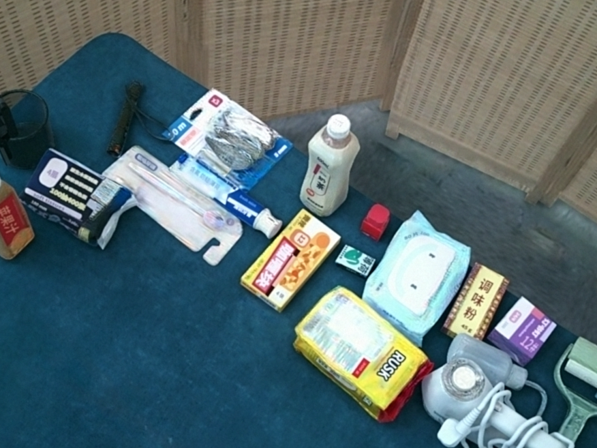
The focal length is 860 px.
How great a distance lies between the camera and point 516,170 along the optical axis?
2.207 metres

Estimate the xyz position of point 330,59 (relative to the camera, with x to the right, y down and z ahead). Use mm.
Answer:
(77, -400, 2097)

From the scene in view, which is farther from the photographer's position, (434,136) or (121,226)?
(434,136)

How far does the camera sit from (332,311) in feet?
3.954

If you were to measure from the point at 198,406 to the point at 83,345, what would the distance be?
188 millimetres

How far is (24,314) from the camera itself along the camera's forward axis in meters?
1.248

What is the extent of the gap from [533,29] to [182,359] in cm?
102.7

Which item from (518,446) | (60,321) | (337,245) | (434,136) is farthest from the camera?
(434,136)

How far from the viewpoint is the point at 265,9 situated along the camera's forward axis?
6.098 feet

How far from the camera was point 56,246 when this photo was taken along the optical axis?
4.257 ft

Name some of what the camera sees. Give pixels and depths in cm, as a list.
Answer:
- yellow snack bag (384, 354): 118.1 cm
- small purple box (517, 326): 124.8 cm
- green lint roller (580, 365): 122.6 cm
- dark blue tissue pack (66, 193): 128.2 cm

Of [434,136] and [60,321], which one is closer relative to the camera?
[60,321]

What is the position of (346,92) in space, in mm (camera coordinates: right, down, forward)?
(126, -345, 2257)

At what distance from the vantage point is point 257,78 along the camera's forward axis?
6.871 feet

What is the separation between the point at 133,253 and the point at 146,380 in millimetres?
198

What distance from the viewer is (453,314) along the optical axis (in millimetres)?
1275

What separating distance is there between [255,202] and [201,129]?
17.3 cm

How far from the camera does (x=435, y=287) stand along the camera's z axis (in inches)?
49.20
